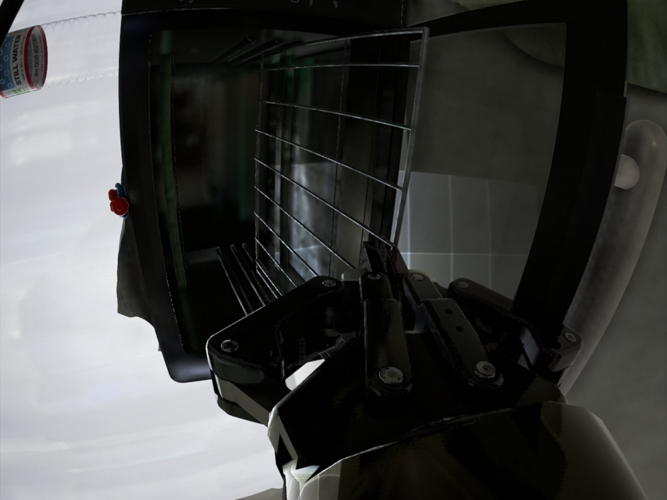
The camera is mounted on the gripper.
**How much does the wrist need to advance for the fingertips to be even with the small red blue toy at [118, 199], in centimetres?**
Approx. 1.5cm

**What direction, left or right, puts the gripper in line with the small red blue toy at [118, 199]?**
Left

